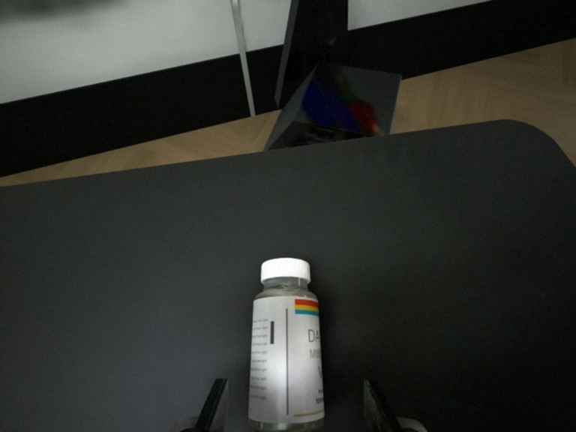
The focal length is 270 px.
the white pill bottle at (x=287, y=328) camera depth (meters): 0.181
camera-to-pixel (x=180, y=82) distance (meters): 1.085
closer to viewer pixel (x=322, y=330) vs pixel (x=492, y=166): pixel (x=322, y=330)
line length the white pill bottle at (x=287, y=328) to pixel (x=180, y=82) (meters): 1.172
est. distance pixel (x=322, y=330) to pixel (x=99, y=330) (meters): 0.188
spatial distance pixel (x=552, y=342) to pixel (x=99, y=379) (meters): 0.364
